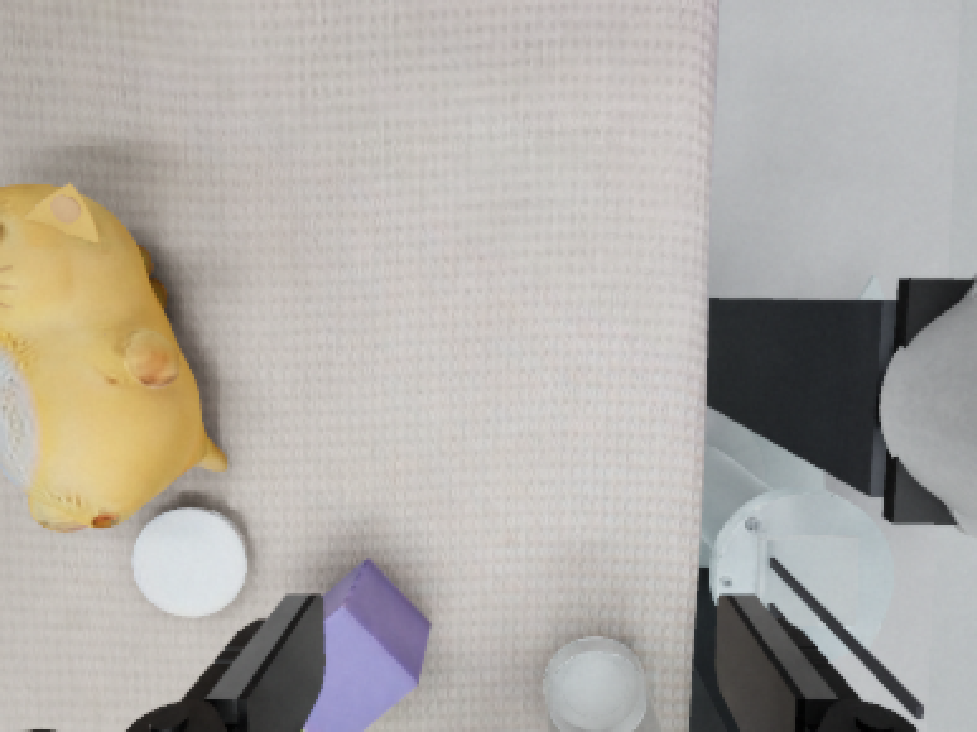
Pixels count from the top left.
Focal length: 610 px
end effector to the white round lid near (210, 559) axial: 0.272 m
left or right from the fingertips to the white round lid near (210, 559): left
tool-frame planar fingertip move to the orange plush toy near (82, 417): left 0.231 m, up 0.008 m
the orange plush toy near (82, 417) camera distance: 0.325 m
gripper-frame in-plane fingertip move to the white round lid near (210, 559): left 0.210 m, down 0.107 m
